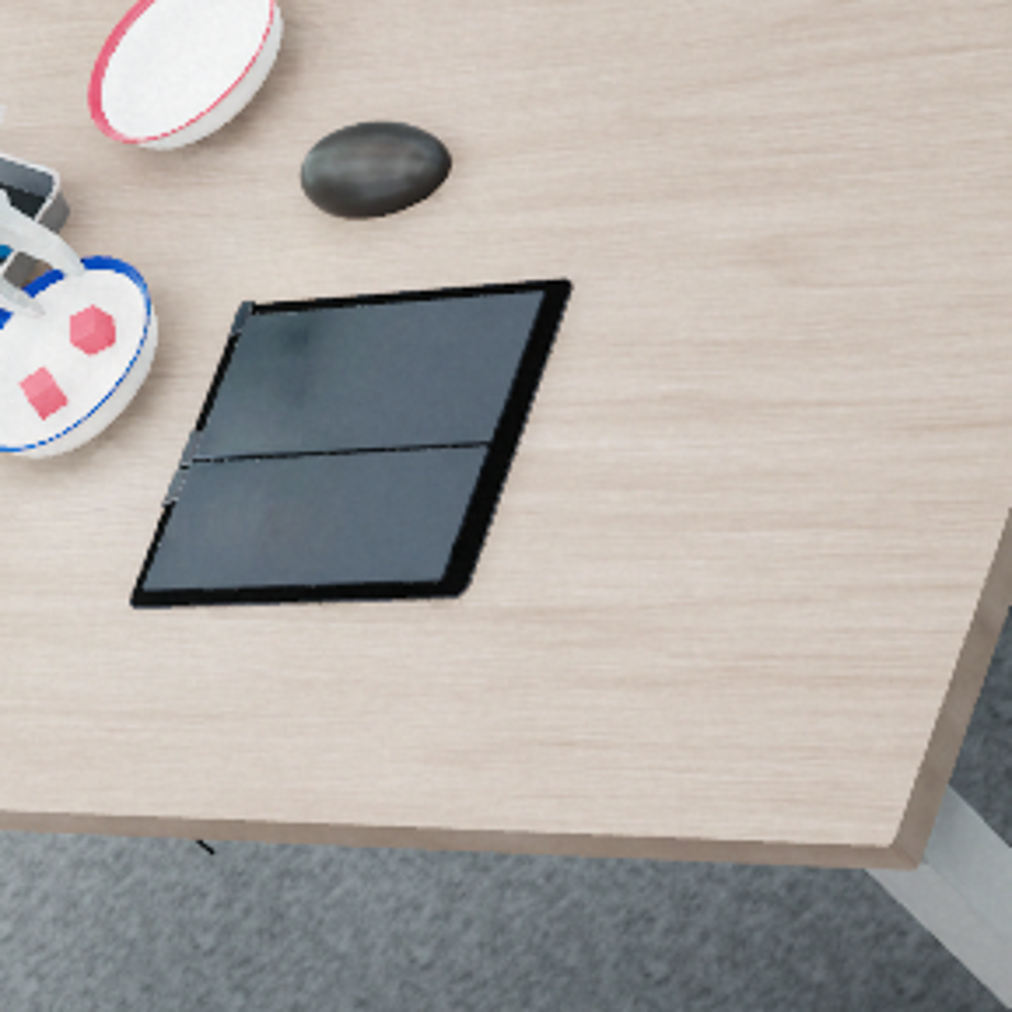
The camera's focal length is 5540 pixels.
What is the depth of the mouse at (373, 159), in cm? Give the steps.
Physical size ~ 5.7 cm
Endpoints: (366, 123), (384, 216)
Size in the image = sqrt((384 - 366)**2 + (216 - 123)**2) = 95 px
Depth = focal length * physical size / size in the image = 5540 * 5.7 / 95 = 332.4 cm
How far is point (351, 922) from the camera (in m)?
4.063
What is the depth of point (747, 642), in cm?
289.8
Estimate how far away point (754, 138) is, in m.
3.121
